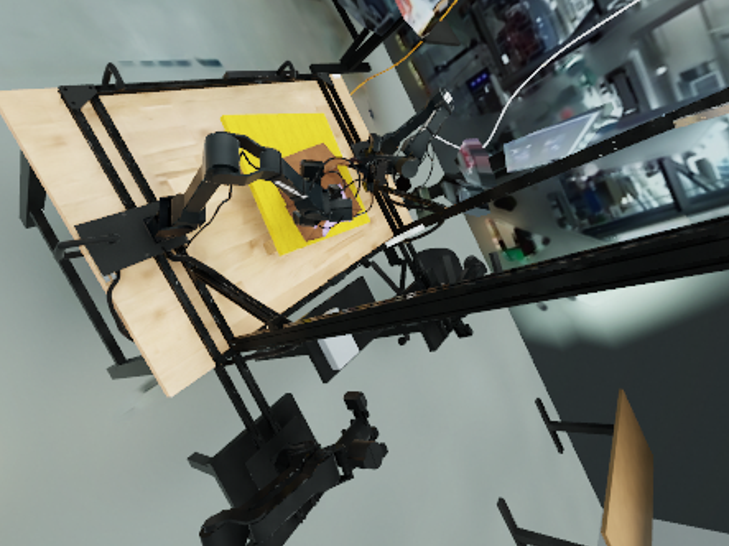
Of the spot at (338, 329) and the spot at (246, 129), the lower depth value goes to the spot at (338, 329).
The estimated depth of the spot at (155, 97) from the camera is 37.5 inches.
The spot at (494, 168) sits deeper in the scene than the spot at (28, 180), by 39.9 inches.
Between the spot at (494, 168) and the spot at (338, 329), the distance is 65.1 inches.
